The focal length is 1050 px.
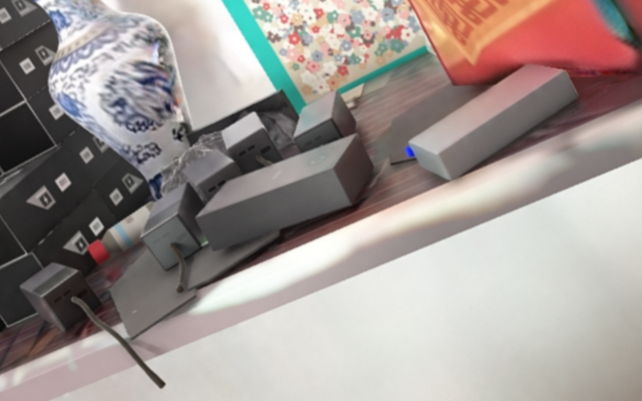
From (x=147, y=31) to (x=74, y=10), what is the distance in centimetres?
10.2

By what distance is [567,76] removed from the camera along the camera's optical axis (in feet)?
3.062

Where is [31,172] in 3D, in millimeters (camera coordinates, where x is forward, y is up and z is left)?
(1344, 36, 371)

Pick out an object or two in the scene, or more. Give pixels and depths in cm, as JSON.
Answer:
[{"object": "grey power bank", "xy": [59, 297], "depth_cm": 116.8}, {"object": "dark grey box", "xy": [327, 192], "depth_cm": 101.5}]

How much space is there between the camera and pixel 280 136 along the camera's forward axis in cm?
139.8

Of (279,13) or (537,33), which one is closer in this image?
(537,33)

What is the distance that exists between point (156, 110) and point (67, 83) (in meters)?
0.121

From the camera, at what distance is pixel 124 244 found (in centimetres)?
135.4

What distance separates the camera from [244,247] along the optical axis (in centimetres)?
106.3

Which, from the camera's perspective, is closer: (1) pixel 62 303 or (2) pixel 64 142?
(1) pixel 62 303

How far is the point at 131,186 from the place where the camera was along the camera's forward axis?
1.560 metres

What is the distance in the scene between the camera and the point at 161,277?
3.771 feet

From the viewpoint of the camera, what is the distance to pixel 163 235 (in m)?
1.143

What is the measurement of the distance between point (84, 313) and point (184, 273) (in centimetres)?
15.4

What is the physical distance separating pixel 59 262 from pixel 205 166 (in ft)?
0.792

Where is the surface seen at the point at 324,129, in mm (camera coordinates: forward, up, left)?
(1172, 80, -4)

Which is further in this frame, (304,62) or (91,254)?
(304,62)

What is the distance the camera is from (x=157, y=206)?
4.032 ft
